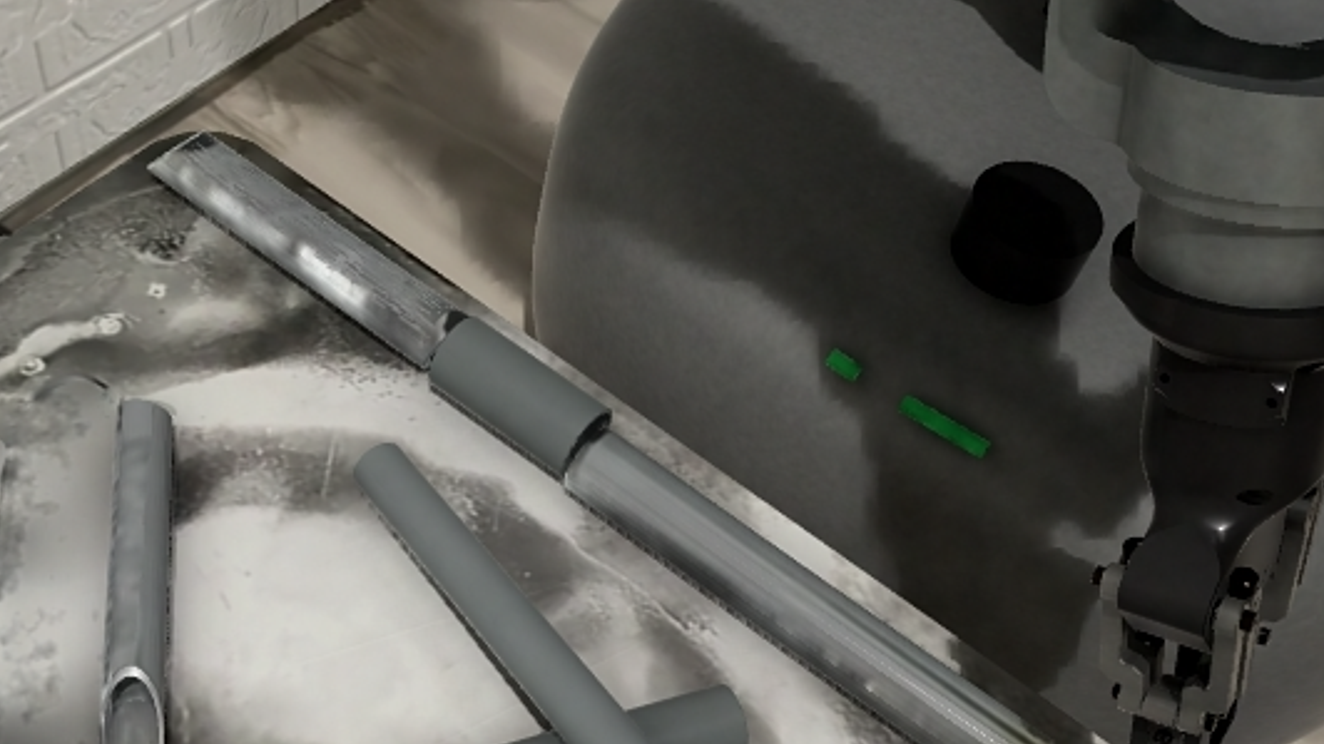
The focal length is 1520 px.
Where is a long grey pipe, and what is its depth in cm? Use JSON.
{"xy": [399, 493], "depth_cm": 55.9}
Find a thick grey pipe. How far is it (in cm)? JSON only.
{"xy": [981, 727], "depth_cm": 53.1}
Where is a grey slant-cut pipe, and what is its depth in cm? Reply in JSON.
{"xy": [128, 732], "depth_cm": 51.9}
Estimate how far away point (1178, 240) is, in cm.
37.4
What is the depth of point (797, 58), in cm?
75.6
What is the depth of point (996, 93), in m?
0.753
